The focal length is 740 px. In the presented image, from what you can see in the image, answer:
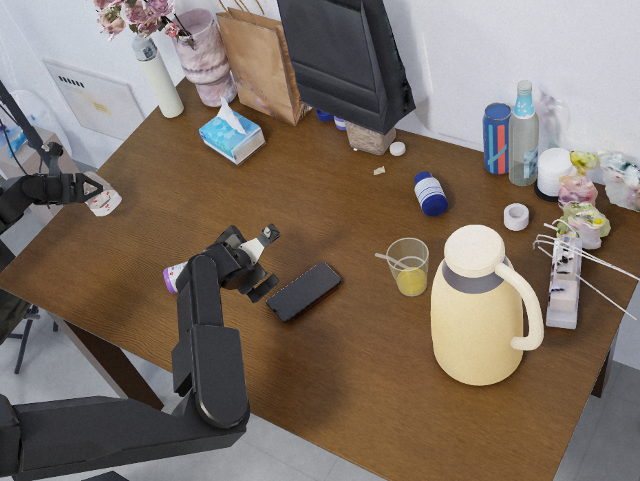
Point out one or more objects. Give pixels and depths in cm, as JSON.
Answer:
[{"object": "black paper bag", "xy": [349, 62], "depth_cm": 156.2}, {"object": "cream kettle", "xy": [491, 344], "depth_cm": 127.1}, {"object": "lamp stand", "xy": [2, 90], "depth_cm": 214.5}, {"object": "dark phone", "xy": [315, 284], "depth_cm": 157.9}, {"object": "clear plastic cup", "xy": [103, 205], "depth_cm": 175.5}]

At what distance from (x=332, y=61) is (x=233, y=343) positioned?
0.710 m

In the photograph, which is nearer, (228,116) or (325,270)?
(325,270)

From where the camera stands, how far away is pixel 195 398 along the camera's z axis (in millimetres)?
1113

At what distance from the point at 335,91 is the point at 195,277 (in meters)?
0.626

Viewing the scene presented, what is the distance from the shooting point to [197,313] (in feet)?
3.977

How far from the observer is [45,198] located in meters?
1.650

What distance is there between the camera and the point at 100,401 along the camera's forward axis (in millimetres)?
1043

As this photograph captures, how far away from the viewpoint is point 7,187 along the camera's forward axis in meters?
1.588

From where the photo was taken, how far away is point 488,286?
118.7cm

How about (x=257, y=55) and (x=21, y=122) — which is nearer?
(x=257, y=55)

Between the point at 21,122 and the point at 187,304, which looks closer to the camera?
the point at 187,304

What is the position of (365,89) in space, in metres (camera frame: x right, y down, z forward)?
(0.096, -0.321, 1.586)

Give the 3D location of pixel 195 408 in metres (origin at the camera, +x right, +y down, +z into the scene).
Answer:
(-0.185, 0.249, 1.103)

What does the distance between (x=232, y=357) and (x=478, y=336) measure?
415 mm

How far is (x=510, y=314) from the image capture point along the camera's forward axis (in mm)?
1241

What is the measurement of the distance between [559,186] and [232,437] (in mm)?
895

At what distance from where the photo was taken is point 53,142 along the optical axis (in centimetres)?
167.7
